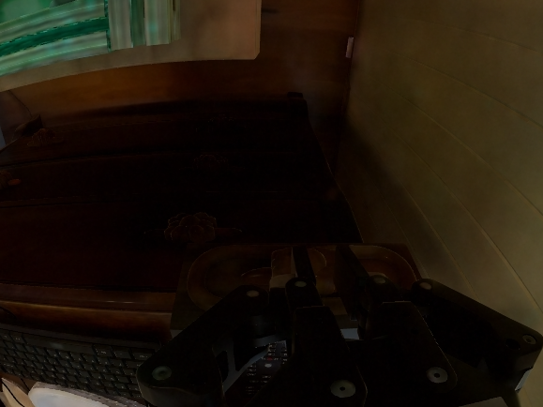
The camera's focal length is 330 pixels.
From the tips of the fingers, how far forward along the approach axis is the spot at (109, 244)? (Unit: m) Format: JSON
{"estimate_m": 0.235}
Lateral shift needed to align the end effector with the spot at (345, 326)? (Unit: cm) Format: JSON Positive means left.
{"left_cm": -2.3}
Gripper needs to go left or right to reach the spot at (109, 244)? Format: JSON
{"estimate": "left"}
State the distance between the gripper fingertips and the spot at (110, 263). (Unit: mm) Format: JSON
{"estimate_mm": 310}
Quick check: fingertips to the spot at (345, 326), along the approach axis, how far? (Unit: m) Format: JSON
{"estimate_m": 0.012}
